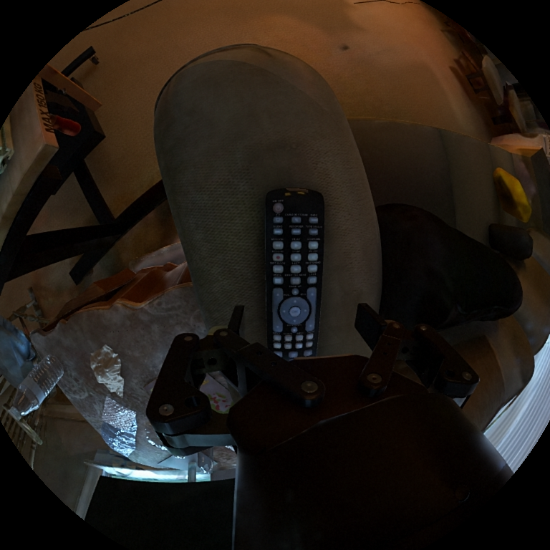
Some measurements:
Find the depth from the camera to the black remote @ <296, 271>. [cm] The black remote @ <296, 271> sits about 17.2 centimetres away.
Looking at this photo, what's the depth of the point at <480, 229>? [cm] The camera is 59.8 centimetres from the point at <480, 229>.
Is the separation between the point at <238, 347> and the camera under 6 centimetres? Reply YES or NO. NO
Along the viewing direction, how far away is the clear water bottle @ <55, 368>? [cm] That's 27.3 centimetres.
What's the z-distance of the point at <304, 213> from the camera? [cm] Maybe 16.4 centimetres.
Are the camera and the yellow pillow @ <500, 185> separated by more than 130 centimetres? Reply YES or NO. NO
